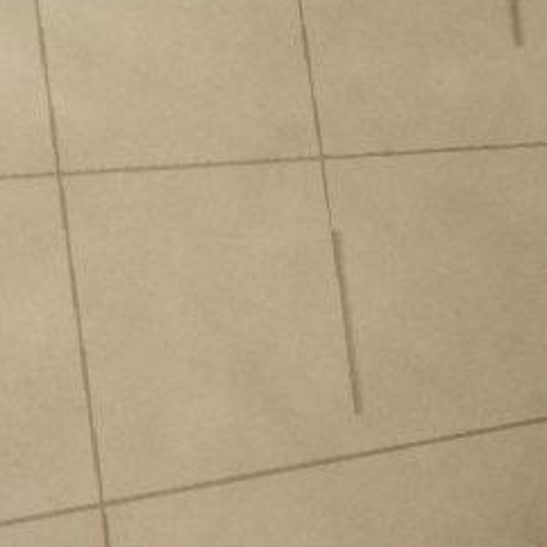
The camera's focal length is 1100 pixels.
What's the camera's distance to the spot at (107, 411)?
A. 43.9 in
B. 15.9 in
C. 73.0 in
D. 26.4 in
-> A. 43.9 in
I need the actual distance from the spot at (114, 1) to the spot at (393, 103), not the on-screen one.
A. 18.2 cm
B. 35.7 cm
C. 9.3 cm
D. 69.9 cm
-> B. 35.7 cm
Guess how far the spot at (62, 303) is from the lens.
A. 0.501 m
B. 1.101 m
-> B. 1.101 m
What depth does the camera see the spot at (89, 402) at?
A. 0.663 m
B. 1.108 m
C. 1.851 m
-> B. 1.108 m
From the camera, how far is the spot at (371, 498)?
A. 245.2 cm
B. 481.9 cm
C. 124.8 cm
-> C. 124.8 cm
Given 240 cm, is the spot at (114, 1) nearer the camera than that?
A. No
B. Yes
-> B. Yes
